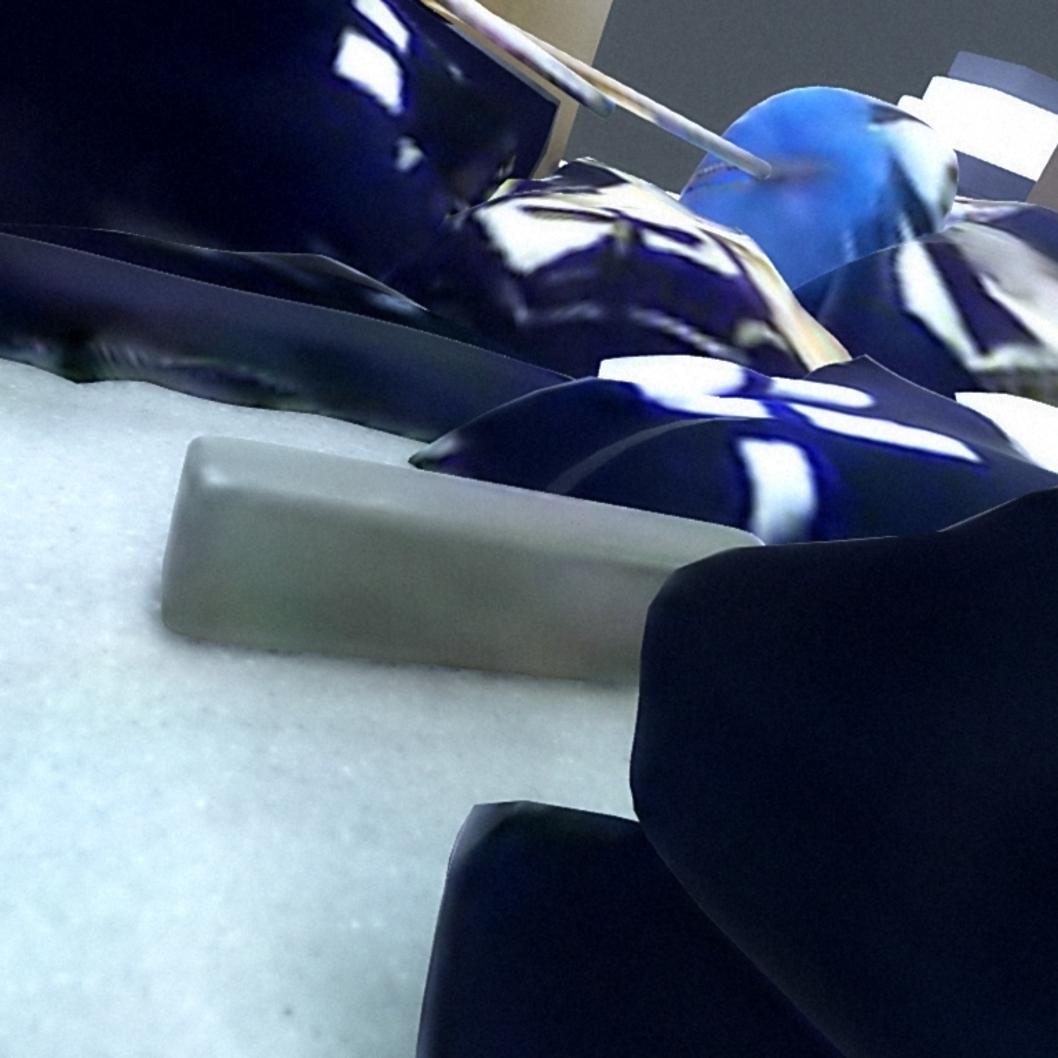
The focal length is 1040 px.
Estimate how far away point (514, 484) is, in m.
0.60
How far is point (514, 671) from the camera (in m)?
0.46
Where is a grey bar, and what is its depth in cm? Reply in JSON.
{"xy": [564, 597], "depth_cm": 44.8}
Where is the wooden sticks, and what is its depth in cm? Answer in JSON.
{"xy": [550, 66], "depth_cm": 90.3}
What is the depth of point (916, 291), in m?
1.01
